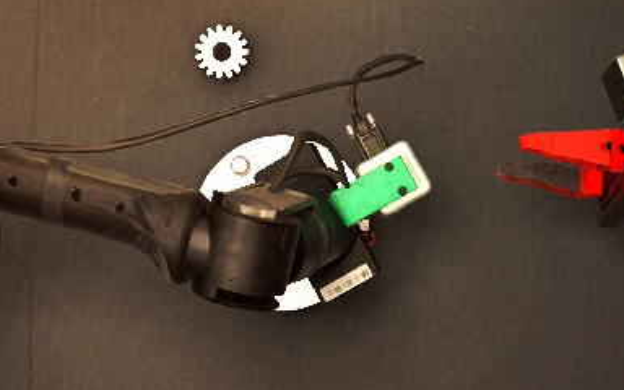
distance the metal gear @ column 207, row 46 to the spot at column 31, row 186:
0.3 metres.
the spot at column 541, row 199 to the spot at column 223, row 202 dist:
0.4 metres.
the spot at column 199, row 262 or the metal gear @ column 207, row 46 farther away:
The metal gear @ column 207, row 46.
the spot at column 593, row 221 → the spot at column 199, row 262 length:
0.4 metres.
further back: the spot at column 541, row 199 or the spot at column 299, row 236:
The spot at column 541, row 199.
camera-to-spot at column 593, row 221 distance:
1.7 metres.
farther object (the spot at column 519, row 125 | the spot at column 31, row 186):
The spot at column 519, row 125.
